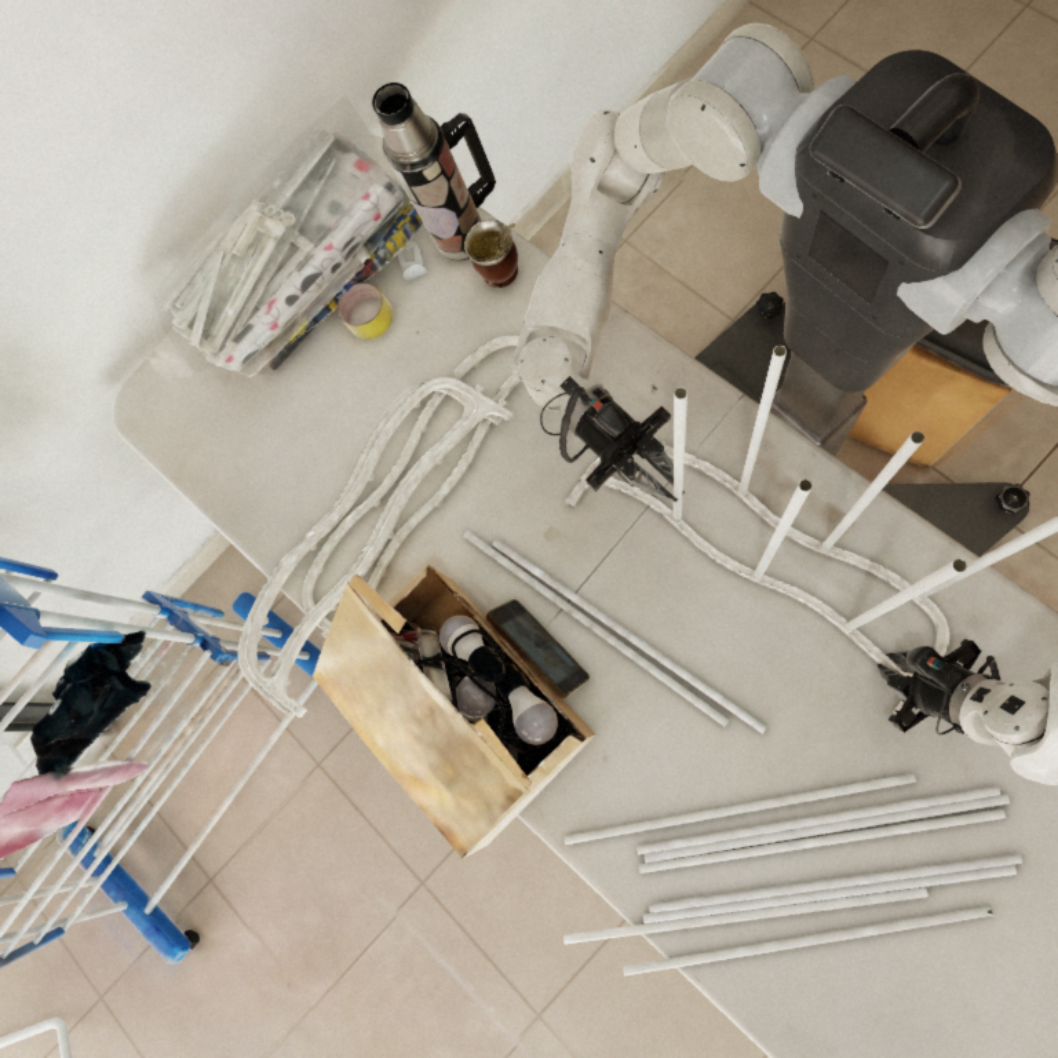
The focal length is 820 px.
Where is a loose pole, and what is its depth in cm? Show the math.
Position in the image: (960, 865)
Edge pixels: (649, 908), (1021, 858)
Size in pixels = sqrt((1021 - 649)**2 + (908 - 858)**2) = 375 px
True size ~ 49.3 cm
Depth = focal length * true size / size in pixels = 820 * 49.3 / 375 = 107.8 cm
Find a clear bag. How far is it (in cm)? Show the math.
Position in the image: (283, 225)
Edge pixels: (179, 353), (377, 155)
Size in pixels = sqrt((377 - 179)**2 + (353 - 155)**2) = 280 px
True size ~ 46.1 cm
Depth = focal length * true size / size in pixels = 820 * 46.1 / 280 = 135.0 cm
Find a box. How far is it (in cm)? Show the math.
Position in the image: (456, 785)
Edge pixels: (342, 595), (531, 799)
Size in pixels = sqrt((531 - 342)**2 + (799 - 595)**2) = 278 px
True size ~ 36.8 cm
Depth = focal length * true size / size in pixels = 820 * 36.8 / 278 = 108.5 cm
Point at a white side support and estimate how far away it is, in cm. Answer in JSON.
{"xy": [280, 693], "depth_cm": 127.7}
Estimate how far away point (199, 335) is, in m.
1.33
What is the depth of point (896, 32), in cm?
217.2
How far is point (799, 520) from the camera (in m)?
1.24
